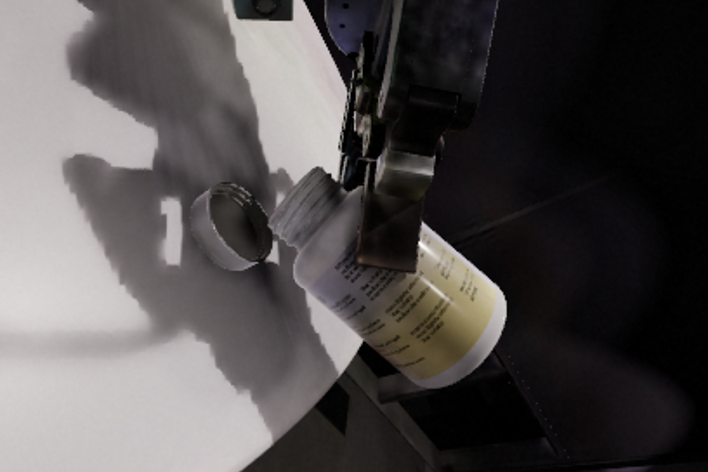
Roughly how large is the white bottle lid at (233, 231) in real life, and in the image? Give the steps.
Physical size ≈ 3.8 cm
Edges: (211, 188), (251, 267)
Apparent size = √((251 - 211)² + (267 - 188)²) = 89 px
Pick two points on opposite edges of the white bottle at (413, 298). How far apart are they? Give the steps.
Physical size ≈ 9.3 cm
Edges: (289, 192), (484, 359)
Apparent size = √((484 - 289)² + (359 - 192)²) = 257 px
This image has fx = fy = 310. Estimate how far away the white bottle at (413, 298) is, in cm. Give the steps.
Depth = focal length · physical size / apparent size = 310 · 9.3 / 257 = 11.2 cm
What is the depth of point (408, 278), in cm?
11.1
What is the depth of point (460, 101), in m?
0.088
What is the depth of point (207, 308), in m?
0.119
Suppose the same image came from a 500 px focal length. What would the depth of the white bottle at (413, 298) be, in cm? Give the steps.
Depth = focal length · physical size / apparent size = 500 · 9.3 / 257 = 18.1 cm
